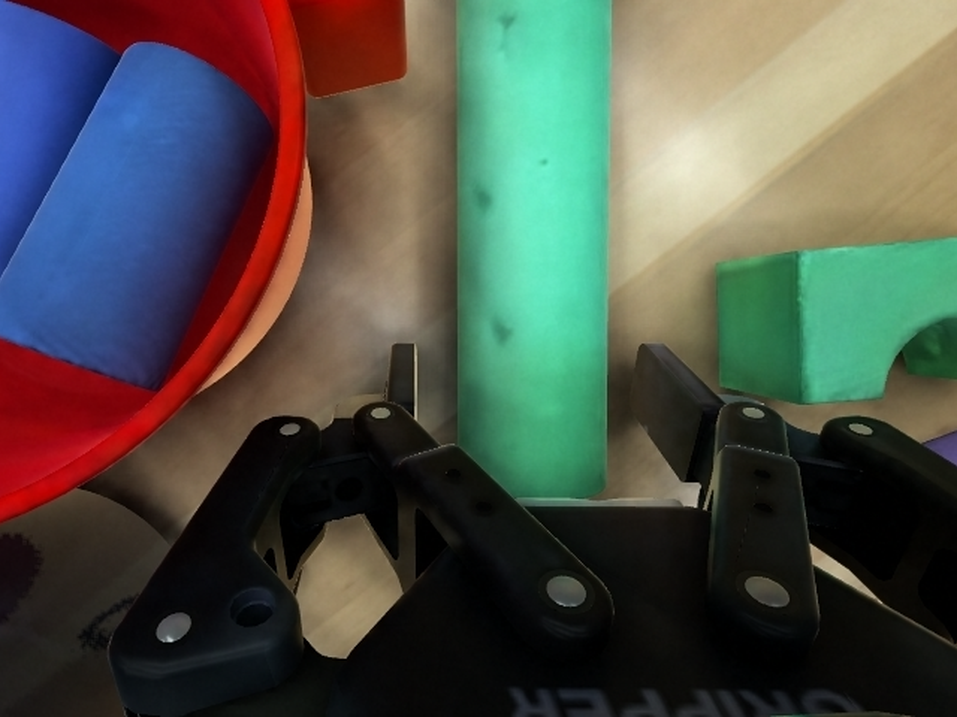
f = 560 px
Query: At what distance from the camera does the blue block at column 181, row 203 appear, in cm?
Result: I'd estimate 12.8 centimeters.
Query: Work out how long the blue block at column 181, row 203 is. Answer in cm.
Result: close to 7.5 centimeters
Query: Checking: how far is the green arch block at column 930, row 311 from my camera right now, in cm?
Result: 13.3 centimeters, roughly.
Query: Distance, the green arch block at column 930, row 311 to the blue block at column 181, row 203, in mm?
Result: 177 millimeters or so.
